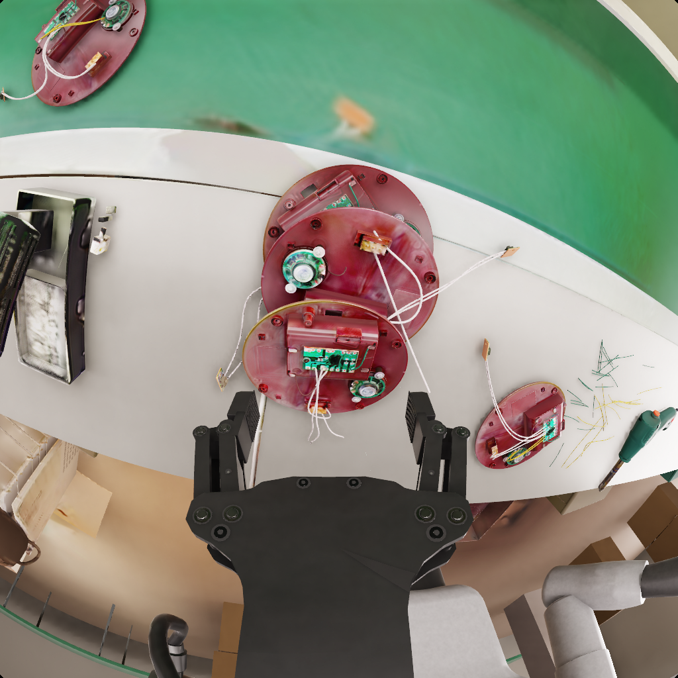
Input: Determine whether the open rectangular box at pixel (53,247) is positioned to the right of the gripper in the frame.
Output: no
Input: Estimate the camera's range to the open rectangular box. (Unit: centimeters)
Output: approx. 19.7 cm
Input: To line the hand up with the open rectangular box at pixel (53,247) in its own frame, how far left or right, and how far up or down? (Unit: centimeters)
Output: left 23.9 cm, up 7.2 cm
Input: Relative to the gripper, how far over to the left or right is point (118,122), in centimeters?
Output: left 16.8 cm
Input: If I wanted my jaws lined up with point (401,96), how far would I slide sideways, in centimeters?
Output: right 4.9 cm
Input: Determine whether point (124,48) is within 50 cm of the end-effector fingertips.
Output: yes
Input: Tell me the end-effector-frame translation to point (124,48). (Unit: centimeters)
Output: left 16.2 cm, up 22.7 cm, forward 11.6 cm
